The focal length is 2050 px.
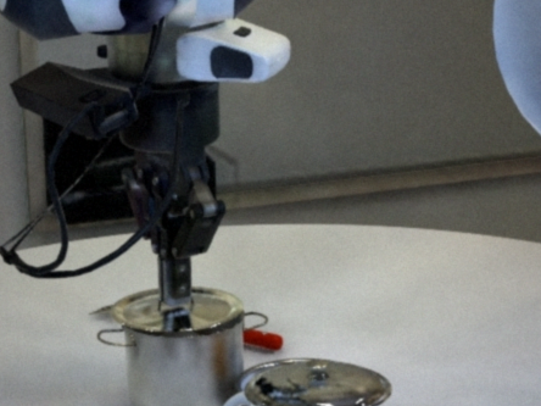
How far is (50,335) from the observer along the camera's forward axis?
173.0cm

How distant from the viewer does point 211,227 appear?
149.4 cm

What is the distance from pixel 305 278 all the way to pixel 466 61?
1.026 meters

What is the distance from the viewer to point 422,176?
2.842 metres

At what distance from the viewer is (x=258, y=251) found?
1.941 meters

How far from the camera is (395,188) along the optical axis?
2.834 m

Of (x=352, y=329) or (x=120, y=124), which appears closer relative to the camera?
(x=120, y=124)

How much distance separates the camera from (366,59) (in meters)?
2.776

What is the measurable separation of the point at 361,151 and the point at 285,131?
116mm

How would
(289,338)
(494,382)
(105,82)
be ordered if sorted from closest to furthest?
(105,82) → (494,382) → (289,338)

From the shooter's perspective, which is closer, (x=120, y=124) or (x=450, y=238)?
(x=120, y=124)

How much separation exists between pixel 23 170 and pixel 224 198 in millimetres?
276

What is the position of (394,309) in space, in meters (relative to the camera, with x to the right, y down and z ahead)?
(0.107, 0.092, 1.776)

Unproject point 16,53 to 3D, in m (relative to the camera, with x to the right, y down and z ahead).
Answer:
(-0.326, -0.192, 2.629)

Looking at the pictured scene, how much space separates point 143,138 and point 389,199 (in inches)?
54.91

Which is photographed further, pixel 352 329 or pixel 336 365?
pixel 352 329

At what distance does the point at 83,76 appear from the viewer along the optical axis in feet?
4.864

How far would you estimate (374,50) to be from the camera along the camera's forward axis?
2777mm

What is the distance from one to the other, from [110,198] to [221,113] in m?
0.195

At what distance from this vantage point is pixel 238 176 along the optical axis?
108.71 inches

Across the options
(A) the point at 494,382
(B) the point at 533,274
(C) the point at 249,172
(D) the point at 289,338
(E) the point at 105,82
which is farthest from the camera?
(C) the point at 249,172

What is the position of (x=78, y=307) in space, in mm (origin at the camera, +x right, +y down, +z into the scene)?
(-168, 92, 1798)

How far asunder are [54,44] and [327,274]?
2.863 ft
